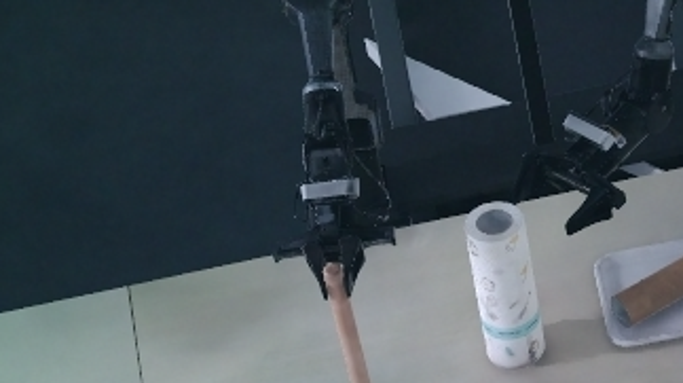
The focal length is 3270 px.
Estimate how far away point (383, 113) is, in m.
5.111
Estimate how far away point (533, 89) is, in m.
4.796
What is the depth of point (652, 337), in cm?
456.0
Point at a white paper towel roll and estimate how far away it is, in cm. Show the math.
Position in the image: (495, 257)
Endpoints: (475, 290), (534, 280)
Size in pixels = sqrt((534 - 475)^2 + (290 - 280)^2) = 60 px
True size: about 8.2 cm
Depth = focal length * true size / size in pixels = 3270 * 8.2 / 60 = 446.9 cm
